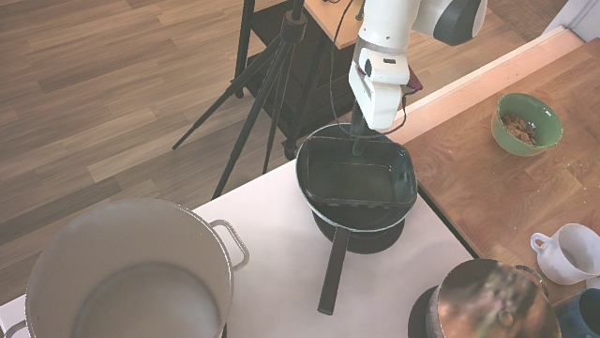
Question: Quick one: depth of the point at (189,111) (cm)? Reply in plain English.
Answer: 212.6 centimeters from the camera.

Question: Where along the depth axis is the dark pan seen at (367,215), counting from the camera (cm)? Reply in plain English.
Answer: Estimated at 92.9 centimeters.

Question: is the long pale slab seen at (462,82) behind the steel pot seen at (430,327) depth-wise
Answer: yes

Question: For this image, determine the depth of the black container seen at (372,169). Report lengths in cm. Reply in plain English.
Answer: The black container seen at (372,169) sits about 97.7 centimeters away.

